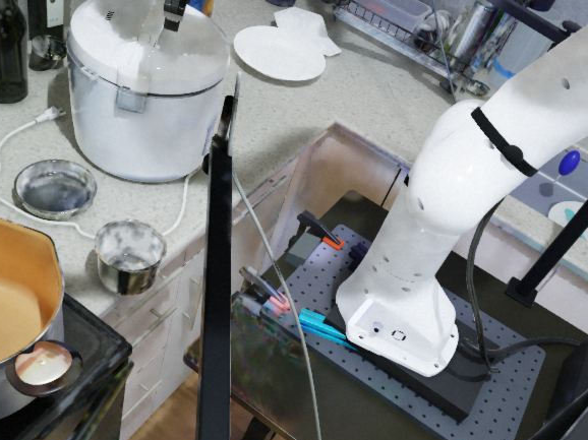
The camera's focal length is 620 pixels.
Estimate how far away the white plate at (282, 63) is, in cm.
151.7
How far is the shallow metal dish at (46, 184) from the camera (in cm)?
98.6
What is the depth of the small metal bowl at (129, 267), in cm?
96.6
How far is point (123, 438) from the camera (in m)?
1.599
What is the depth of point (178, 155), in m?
1.102
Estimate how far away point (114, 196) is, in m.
1.102
